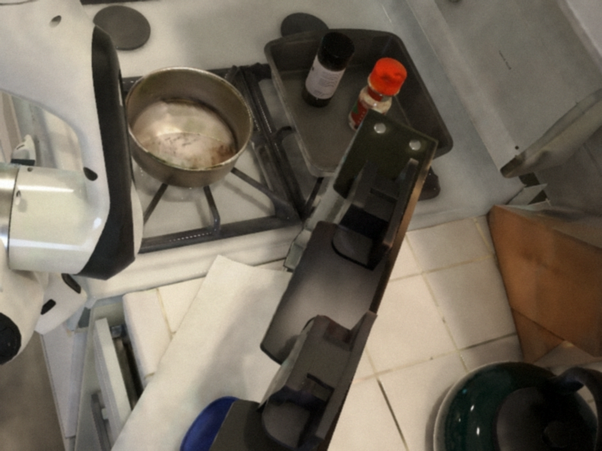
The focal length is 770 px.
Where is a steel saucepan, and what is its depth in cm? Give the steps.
Pixel: (168, 106)
Opposite edges: (183, 66), (198, 187)
Size in the image = √((198 − 183)² + (187 − 66)²) = 122 px
Real size ≈ 16.1 cm
Distance = focal length × real size / size in the image = 770 × 16.1 / 122 = 101.6 cm
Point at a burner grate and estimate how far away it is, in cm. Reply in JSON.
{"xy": [212, 232], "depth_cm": 95.6}
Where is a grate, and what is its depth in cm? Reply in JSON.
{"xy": [276, 140], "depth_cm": 105.6}
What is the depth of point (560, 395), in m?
0.86
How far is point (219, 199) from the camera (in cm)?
103.0
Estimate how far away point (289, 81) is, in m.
1.09
